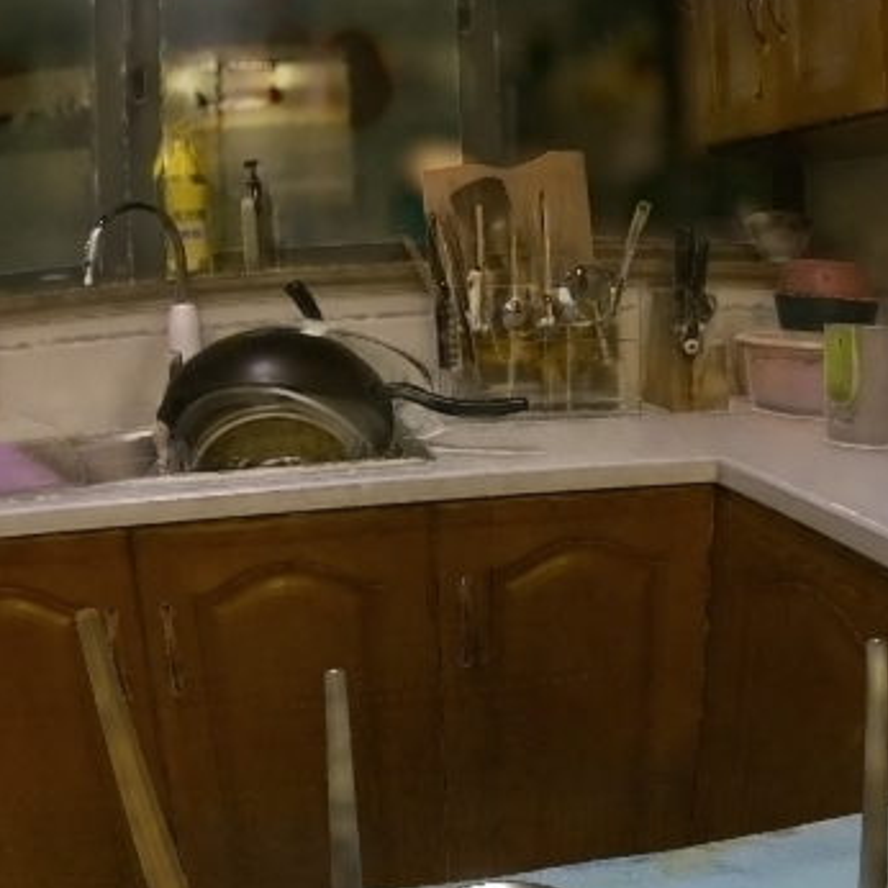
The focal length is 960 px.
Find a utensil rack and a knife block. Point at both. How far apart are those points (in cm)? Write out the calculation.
Utensil rack: pixel (581, 370), depth ≈ 151.9 cm
Knife block: pixel (686, 324), depth ≈ 156.3 cm
Offset across the image ≈ 21.2 cm
Depth offset = 156.3 − 151.9 = 4.4 cm
Total distance = √(offset across the image² + depth offset²) = √(21.2² + 4.4²) = 21.7 cm
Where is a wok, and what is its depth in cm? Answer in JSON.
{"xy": [234, 383], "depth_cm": 116.2}
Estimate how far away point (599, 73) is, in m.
1.727
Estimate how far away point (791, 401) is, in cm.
149.1
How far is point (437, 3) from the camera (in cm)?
163.8
